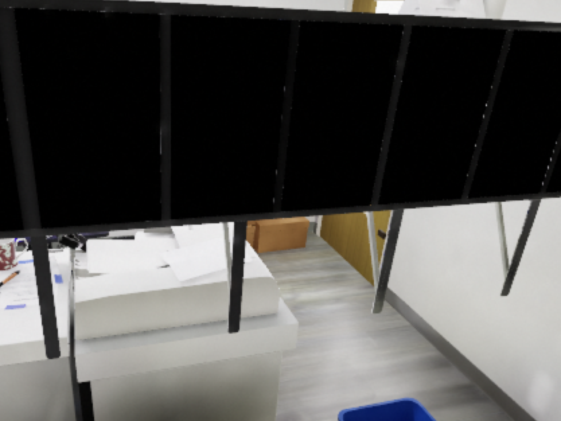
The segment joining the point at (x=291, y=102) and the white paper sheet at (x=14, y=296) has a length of 99.3 centimetres.
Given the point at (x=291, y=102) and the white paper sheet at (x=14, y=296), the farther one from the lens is the white paper sheet at (x=14, y=296).
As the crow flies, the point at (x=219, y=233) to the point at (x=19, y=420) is 77.9 centimetres.
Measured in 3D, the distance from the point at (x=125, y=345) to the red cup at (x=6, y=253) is 60.0 centimetres.
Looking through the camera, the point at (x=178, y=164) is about 92.9 centimetres away.
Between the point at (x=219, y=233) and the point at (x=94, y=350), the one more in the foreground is the point at (x=94, y=350).
